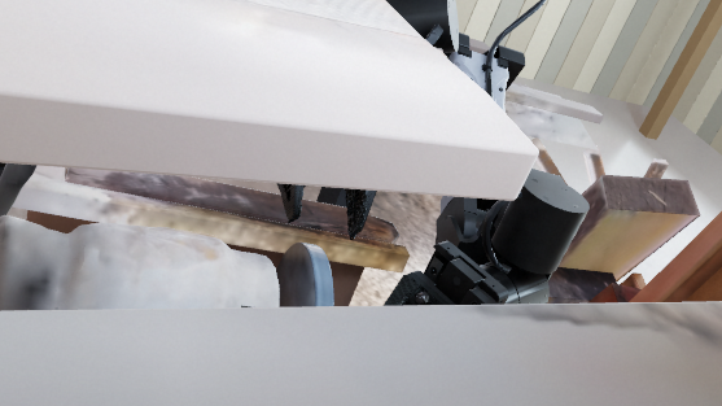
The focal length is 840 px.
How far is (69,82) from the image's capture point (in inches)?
10.62

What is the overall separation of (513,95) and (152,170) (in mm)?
2228

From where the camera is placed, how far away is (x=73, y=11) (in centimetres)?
32.1

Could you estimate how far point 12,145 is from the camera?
0.262 m

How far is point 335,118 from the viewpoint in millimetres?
318

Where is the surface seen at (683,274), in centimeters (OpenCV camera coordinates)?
(43.9, 9.7, 114.6)

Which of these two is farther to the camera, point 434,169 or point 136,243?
point 136,243

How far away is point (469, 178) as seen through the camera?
0.353 meters

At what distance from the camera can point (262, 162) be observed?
30.5 cm

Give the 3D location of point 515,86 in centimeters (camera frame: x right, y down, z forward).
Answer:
(45.6, -34.5, 249.8)

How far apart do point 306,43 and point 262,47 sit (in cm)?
3.0

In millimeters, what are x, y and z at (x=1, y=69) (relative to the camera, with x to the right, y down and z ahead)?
(-112, -42, 262)

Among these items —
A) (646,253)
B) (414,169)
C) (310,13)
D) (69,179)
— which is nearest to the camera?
(414,169)

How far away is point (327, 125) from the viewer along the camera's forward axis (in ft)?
1.018

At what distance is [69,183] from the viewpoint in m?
0.655

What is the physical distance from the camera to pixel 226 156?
0.973 feet

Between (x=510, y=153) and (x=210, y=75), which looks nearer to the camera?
(x=210, y=75)

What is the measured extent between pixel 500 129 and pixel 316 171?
0.097 metres

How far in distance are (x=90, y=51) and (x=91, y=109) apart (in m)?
0.039

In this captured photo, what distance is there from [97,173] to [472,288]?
0.314 metres

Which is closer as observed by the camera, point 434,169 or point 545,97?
point 434,169

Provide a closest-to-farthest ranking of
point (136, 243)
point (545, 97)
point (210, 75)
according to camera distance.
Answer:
point (210, 75) < point (136, 243) < point (545, 97)

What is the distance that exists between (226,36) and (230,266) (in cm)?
27.7
